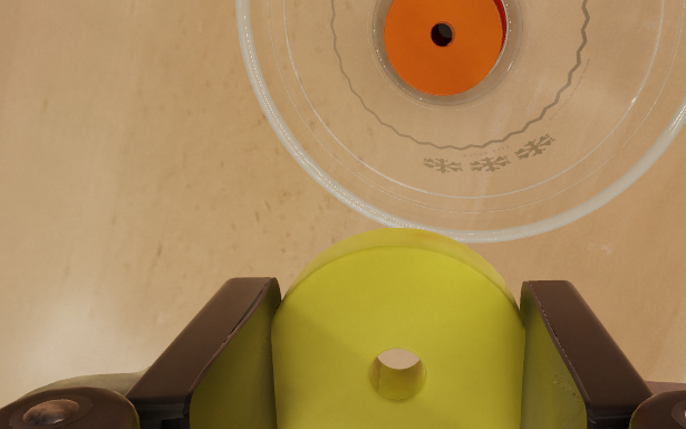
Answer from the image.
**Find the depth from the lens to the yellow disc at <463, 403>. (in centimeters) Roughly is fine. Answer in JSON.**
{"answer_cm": 9}

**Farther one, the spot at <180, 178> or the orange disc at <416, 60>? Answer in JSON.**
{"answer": "spot at <180, 178>"}

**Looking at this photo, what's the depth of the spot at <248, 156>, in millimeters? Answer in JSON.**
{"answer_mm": 257}

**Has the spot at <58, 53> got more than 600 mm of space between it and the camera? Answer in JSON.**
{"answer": false}

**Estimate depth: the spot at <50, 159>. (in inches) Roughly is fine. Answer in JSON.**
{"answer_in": 10}

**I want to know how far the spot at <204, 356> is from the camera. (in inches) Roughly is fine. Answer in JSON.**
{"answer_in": 3}

